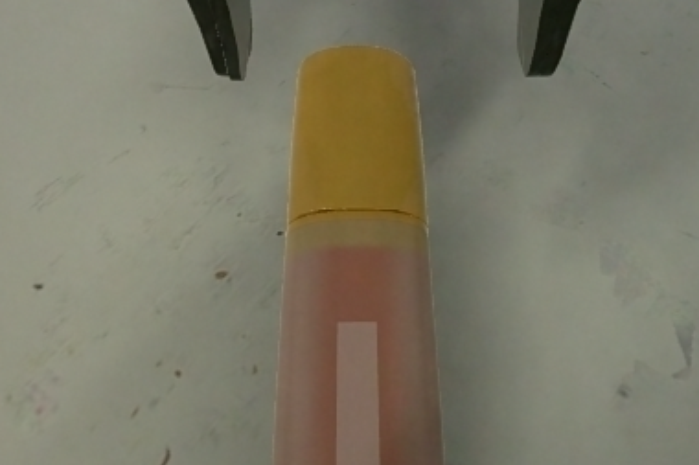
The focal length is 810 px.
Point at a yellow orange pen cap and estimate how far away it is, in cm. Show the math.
Location: (352, 90)
Opposite edges: (292, 136), (421, 138)
Apparent span = sqrt((421 - 292)^2 + (138 - 136)^2) = 129 px
True span ≈ 2.3 cm
Depth = focal length * true span / apparent span = 810 * 2.3 / 129 = 14.4 cm
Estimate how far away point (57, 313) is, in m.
0.200
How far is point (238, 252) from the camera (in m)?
0.214
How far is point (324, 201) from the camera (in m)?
0.131
